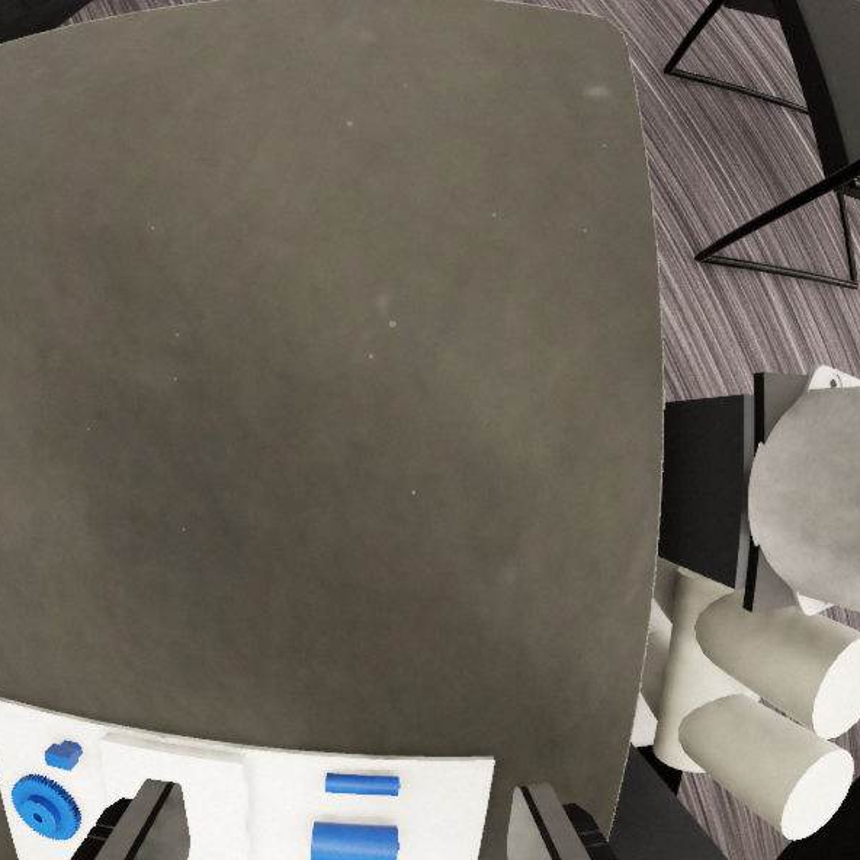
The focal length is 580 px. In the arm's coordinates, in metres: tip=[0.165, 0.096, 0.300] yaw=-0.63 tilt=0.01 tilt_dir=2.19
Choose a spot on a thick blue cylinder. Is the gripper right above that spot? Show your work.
Thick blue cylinder: at (350, 846)
Where the gripper would land: (363, 567)
Gap right in the image ≈ -0.008 m
Gap up in the image ≈ -0.189 m
Image right, in the arm's axes = (cos(yaw), sin(yaw)) = (cos(-0.63), sin(-0.63)) = (0.808, -0.589)
Image up, in the arm's axes = (-sin(yaw), cos(yaw)) = (0.589, 0.808)
Move = gap right × image right + gap up × image up = -0.008 × (0.808, -0.589) + (-0.189) × (0.589, 0.808) = (-0.118, -0.148) m
Goal = tip + move = (0.165, 0.096) + (-0.118, -0.148) = (0.047, -0.052) m
Length of the move = √((-0.118)² + (-0.148)²) = 0.189 m
Lined up (within 0.02 m)? 0.189 ≥ 0.02, so no
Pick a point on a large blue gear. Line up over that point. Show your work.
Large blue gear: at (51, 821)
Where the gripper would land: (363, 567)
Gap right in the image ≈ -0.238 m
Gap up in the image ≈ -0.211 m
Image right, in the arm's axes = (cos(yaw), sin(yaw)) = (cos(-0.63), sin(-0.63)) = (0.808, -0.589)
Image up, in the arm's axes = (-sin(yaw), cos(yaw)) = (0.589, 0.808)
Move = gap right × image right + gap up × image up = -0.238 × (0.808, -0.589) + (-0.211) × (0.589, 0.808) = (-0.317, -0.030) m
Goal = tip + move = (0.165, 0.096) + (-0.317, -0.030) = (-0.152, 0.066) m
Length of the move = √((-0.317)² + (-0.030)²) = 0.318 m
Lined up before the move (within 0.02 m)? 0.318 ≥ 0.02, so no
